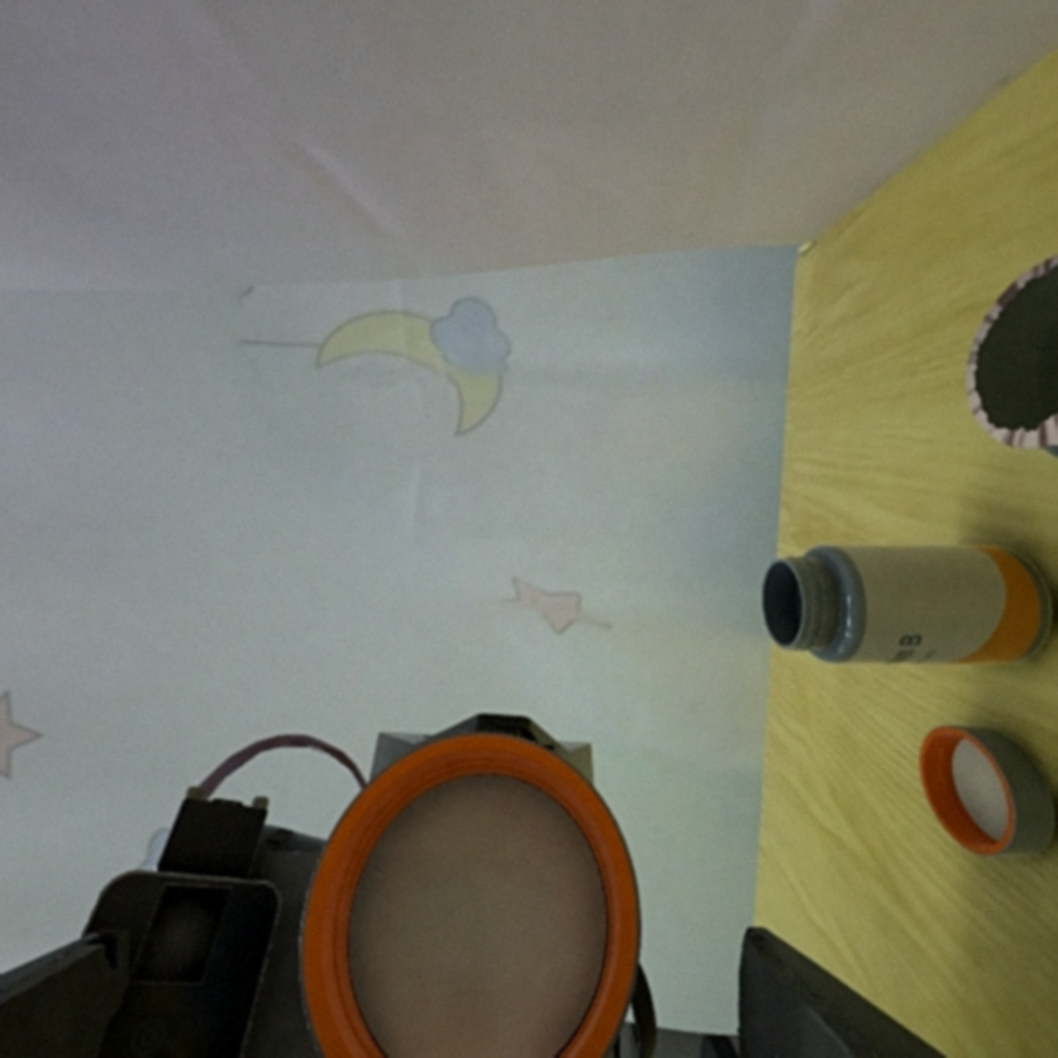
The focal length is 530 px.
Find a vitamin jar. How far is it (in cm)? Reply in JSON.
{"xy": [910, 612], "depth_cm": 20.4}
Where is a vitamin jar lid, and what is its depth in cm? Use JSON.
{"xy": [966, 795], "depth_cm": 24.1}
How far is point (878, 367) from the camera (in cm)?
30.9
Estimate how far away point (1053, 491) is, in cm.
20.5
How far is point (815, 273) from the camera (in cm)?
37.8
